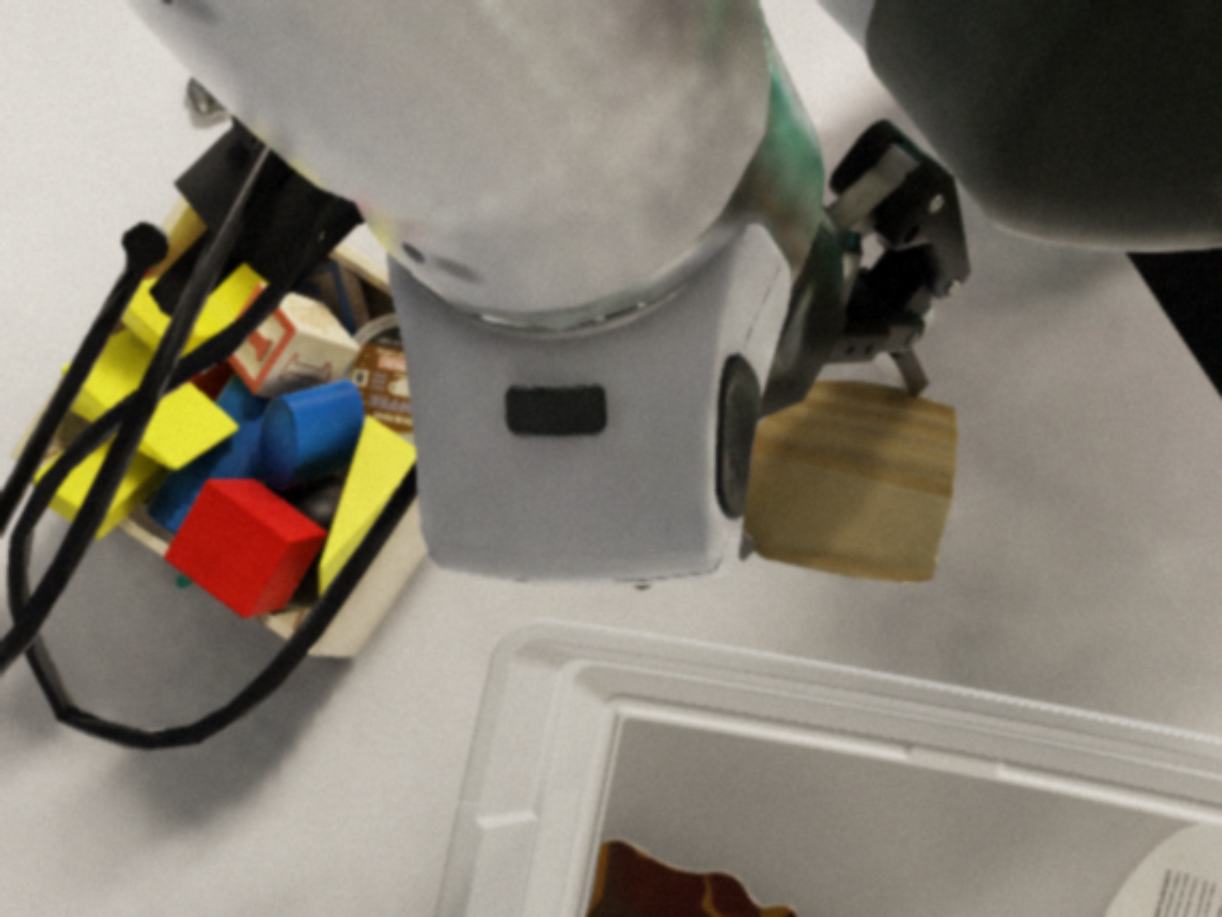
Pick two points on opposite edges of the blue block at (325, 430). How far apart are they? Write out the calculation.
Actual size ≈ 3.9 cm
Edges: (258, 449), (364, 420)
Size in pixels = sqrt((364 - 258)^2 + (449 - 420)^2) = 110 px
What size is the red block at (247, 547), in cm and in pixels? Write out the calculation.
Actual size ≈ 4.5 cm
Edges: (190, 509), (299, 582)
Size in pixels = sqrt((299 - 190)^2 + (582 - 509)^2) = 131 px
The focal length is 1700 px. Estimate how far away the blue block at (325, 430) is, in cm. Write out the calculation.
Distance from the camera = focal length * actual size / size in pixels = 1700 * 3.9 / 110 = 60.3 cm
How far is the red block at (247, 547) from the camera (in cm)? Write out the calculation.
Distance from the camera = focal length * actual size / size in pixels = 1700 * 4.5 / 131 = 58.4 cm
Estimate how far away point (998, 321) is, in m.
0.676
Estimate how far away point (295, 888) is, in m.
0.671
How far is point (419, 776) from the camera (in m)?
0.672
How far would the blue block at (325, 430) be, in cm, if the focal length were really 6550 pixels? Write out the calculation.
Distance from the camera = focal length * actual size / size in pixels = 6550 * 3.9 / 110 = 232.2 cm
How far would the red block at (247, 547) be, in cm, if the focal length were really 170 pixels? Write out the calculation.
Distance from the camera = focal length * actual size / size in pixels = 170 * 4.5 / 131 = 5.8 cm
